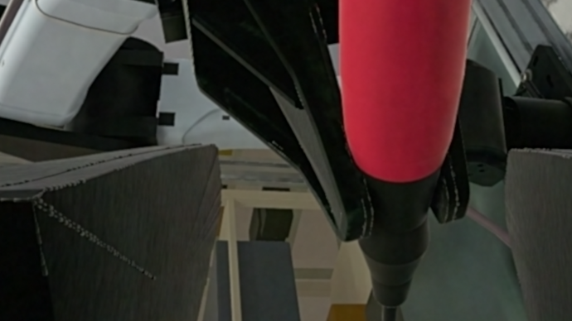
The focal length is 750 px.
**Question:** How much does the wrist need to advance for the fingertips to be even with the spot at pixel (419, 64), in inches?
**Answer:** That'd be 1.2in.

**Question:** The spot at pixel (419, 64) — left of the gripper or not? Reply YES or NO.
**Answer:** NO.

